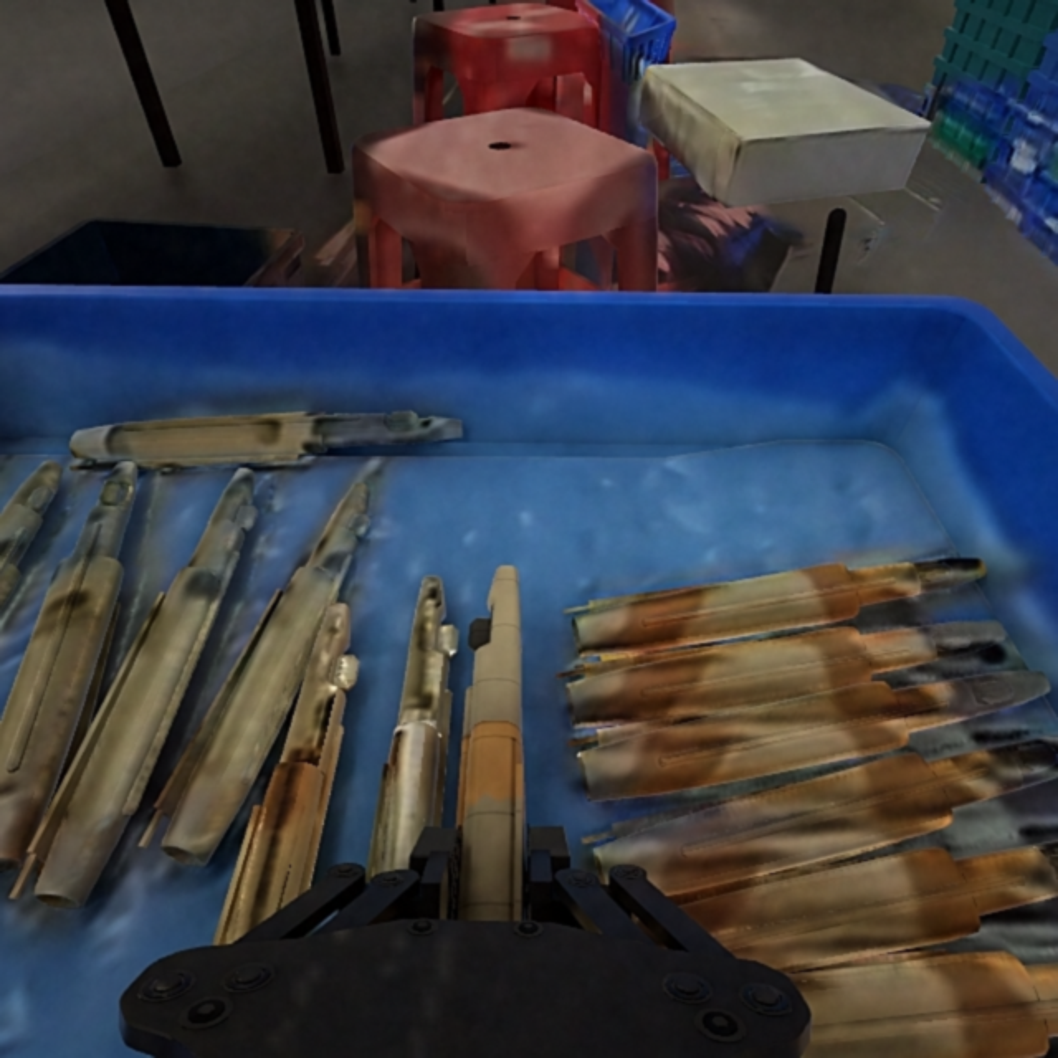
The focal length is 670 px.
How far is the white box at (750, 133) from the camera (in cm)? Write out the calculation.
Physical span ≈ 34.6 cm
Opposite edges: (653, 138), (930, 124)
Apparent span = √((930 - 653)² + (138 - 124)²) = 277 px
Distance from the camera = focal length × physical span / apparent span = 670 × 34.6 / 277 = 83.7 cm
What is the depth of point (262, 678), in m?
0.211
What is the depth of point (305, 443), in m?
0.301
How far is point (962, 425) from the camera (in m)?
0.277
